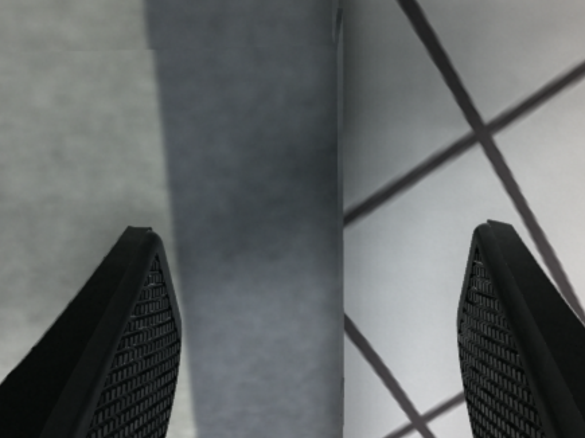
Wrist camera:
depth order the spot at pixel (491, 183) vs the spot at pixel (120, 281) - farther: The spot at pixel (491, 183).
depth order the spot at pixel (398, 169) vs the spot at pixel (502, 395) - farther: The spot at pixel (398, 169).
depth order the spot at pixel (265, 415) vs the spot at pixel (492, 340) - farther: The spot at pixel (265, 415).
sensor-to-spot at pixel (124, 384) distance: 76 millimeters.
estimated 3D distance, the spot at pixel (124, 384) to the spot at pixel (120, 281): 12 millimeters.
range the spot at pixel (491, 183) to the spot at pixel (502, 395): 56 millimeters.
